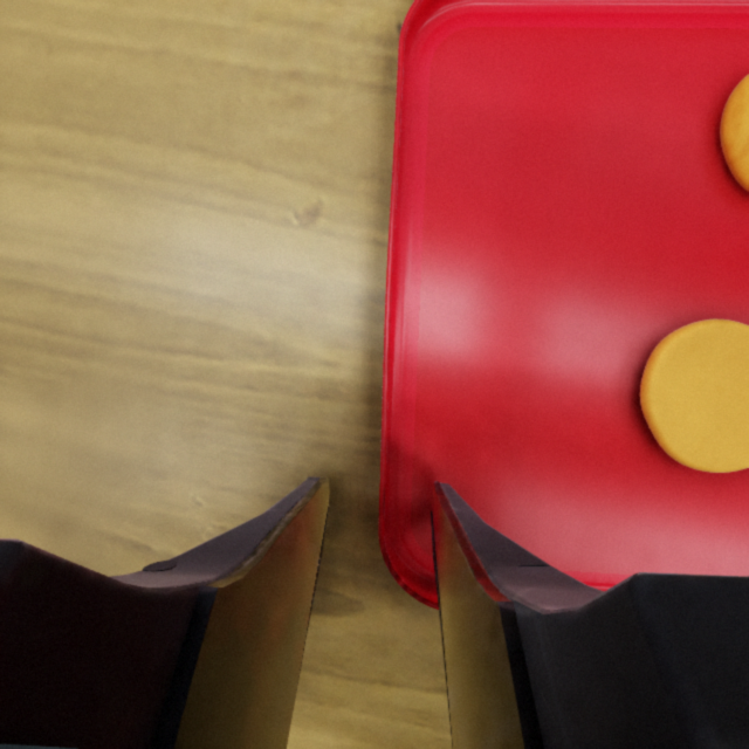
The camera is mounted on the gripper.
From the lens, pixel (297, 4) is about 15.2 cm away.
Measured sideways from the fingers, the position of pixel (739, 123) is 9.9 cm right.
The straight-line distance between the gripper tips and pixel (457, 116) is 11.1 cm.
